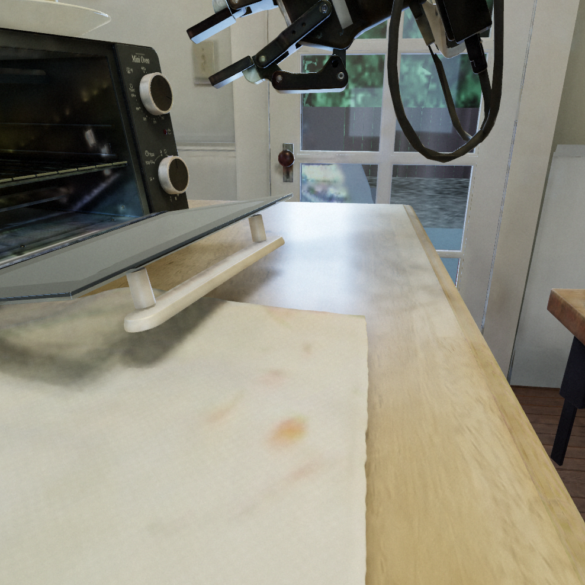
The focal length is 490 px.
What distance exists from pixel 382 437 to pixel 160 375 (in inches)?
5.25

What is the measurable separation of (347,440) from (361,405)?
0.098 ft

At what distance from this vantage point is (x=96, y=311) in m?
0.352

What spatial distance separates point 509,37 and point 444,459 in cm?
165.3

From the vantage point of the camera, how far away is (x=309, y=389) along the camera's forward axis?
27.2 cm

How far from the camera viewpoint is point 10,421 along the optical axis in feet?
0.814

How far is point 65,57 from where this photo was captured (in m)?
0.506

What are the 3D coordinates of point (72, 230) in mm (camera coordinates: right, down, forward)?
(-225, -64, 496)

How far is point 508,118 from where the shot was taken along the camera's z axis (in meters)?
1.584

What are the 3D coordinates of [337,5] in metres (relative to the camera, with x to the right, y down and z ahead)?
(0.033, -0.215, 0.364)

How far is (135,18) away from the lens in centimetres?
161.4

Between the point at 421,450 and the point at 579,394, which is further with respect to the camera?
the point at 579,394

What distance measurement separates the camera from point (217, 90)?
1.669m

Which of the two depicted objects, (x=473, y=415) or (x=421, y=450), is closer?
(x=421, y=450)

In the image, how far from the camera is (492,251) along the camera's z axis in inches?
68.88

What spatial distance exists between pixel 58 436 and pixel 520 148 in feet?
5.601

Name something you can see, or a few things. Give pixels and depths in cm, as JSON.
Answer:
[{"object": "white plate", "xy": [74, 22], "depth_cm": 41.1}, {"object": "black toaster oven", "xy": [64, 155], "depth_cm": 55.2}]
